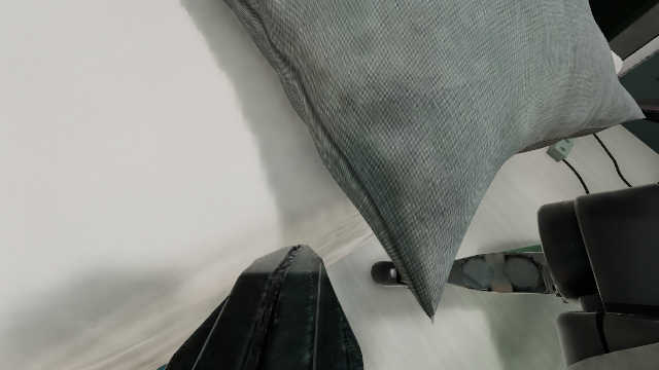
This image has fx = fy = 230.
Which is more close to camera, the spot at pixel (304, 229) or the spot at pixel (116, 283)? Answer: The spot at pixel (116, 283).
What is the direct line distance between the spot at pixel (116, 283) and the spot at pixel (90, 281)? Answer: 1.2 centimetres.
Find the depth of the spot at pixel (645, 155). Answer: 112.9 centimetres.
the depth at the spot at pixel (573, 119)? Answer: 14.4 centimetres.
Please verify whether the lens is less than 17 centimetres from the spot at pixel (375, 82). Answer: Yes.
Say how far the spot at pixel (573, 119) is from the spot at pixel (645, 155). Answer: 169.6 centimetres.
